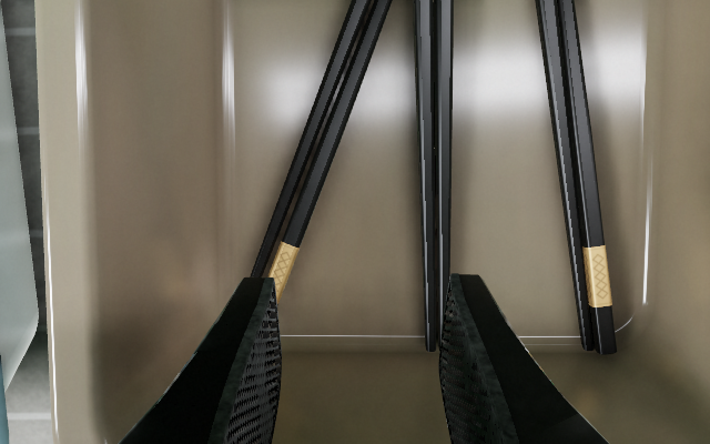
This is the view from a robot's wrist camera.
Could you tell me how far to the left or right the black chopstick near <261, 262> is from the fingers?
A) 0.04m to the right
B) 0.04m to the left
B
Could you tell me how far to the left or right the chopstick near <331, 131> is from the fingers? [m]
0.01m to the left
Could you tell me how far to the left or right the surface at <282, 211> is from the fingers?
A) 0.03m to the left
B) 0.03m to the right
A
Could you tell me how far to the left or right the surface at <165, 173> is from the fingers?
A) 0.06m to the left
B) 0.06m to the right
A
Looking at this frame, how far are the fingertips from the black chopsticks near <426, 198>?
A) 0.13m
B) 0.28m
A
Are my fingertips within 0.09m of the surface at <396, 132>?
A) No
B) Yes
A
